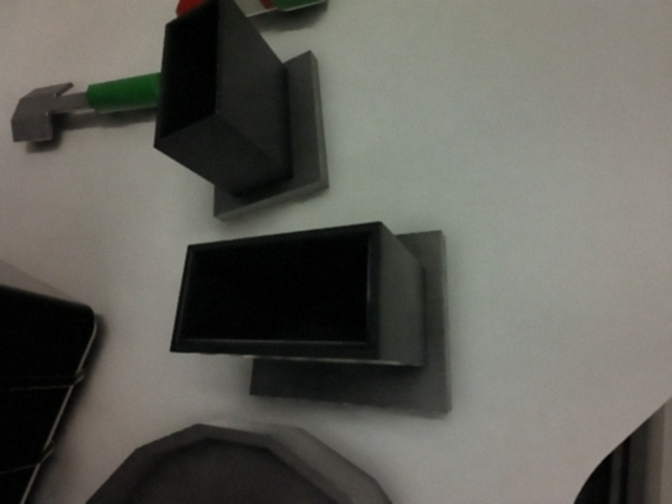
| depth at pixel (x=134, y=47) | 0.219 m. |
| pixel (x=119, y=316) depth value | 0.159 m. |
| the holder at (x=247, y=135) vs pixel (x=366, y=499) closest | Pixel (x=366, y=499). |
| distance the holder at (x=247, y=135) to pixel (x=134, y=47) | 0.166 m. |
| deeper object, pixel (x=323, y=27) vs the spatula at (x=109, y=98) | The spatula at (x=109, y=98). |
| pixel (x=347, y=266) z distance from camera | 0.091 m. |
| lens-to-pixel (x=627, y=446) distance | 0.485 m. |
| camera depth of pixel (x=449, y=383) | 0.094 m. |
